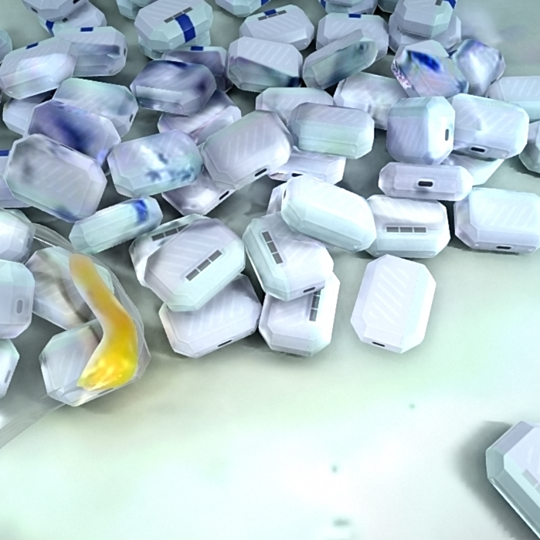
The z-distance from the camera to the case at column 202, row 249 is 294 millimeters.
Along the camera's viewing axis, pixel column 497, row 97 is 372 millimeters out.
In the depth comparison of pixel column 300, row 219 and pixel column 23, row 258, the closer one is pixel column 300, row 219.
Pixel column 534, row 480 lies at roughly 248 millimeters from the camera.
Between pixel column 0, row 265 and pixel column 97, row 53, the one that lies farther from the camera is pixel column 97, row 53.
